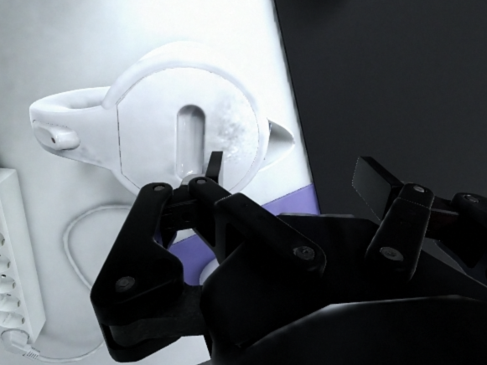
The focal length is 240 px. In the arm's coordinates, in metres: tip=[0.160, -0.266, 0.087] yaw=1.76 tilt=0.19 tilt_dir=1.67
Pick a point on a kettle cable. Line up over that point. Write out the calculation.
Kettle cable: pixel (84, 214)
Where the gripper would land: (259, 126)
Gap right in the picture ≈ -0.230 m
Gap up in the picture ≈ -0.162 m
Picture right, in the arm's axes = (cos(yaw), sin(yaw)) = (cos(1.76), sin(1.76)) = (-0.188, 0.982)
Picture up, in the arm's axes = (-sin(yaw), cos(yaw)) = (-0.982, -0.188)
Move = gap right * picture right + gap up * picture up = -0.230 * (-0.188, 0.982) + (-0.162) * (-0.982, -0.188) = (0.202, -0.195) m
Goal = tip + move = (0.160, -0.266) + (0.202, -0.195) = (0.362, -0.461) m
Distance to move = sqrt(0.202^2 + (-0.195)^2) = 0.281 m
Already lined up (within 0.02 m)? 0.281 >= 0.02, so no
